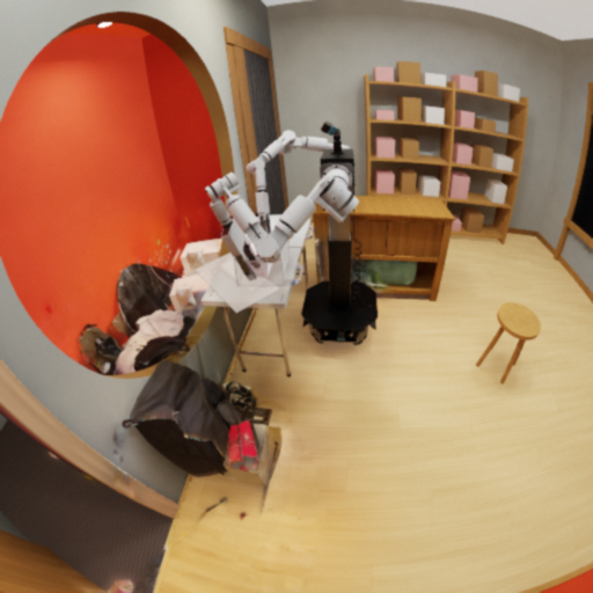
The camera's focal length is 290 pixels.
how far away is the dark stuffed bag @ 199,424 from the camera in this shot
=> roughly 1.10 m
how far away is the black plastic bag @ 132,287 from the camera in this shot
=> roughly 1.83 m
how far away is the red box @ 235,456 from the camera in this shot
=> roughly 1.15 m
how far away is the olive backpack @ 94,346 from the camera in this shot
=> roughly 1.40 m
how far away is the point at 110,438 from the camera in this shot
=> roughly 0.84 m
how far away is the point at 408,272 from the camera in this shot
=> roughly 2.26 m
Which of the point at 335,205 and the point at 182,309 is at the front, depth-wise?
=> the point at 335,205
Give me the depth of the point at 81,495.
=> roughly 1.16 m
